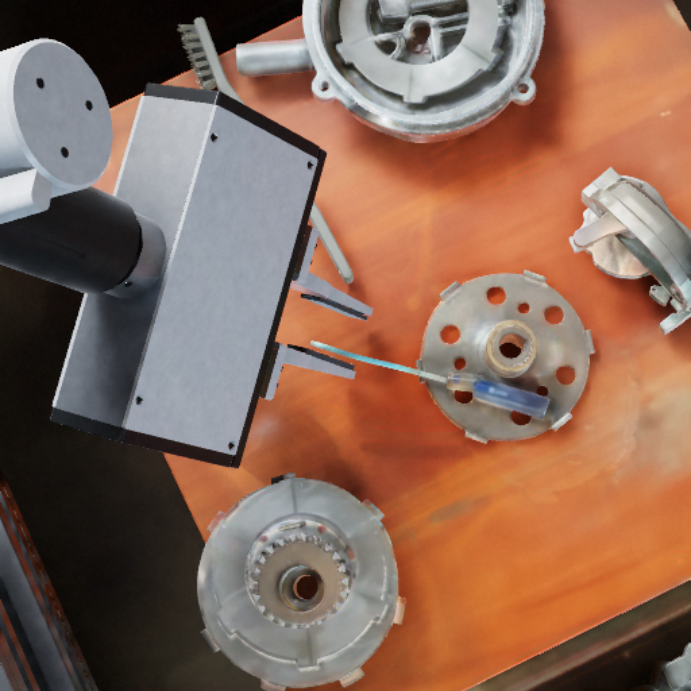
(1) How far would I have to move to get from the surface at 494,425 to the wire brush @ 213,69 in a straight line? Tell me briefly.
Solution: 24.1 centimetres or so.
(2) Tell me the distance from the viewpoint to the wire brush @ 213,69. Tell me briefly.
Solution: Somewhere near 84.0 centimetres.
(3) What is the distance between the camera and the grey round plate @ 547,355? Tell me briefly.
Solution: 81.5 centimetres, roughly.
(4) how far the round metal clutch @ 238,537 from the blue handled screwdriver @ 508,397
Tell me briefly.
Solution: approx 15.4 centimetres
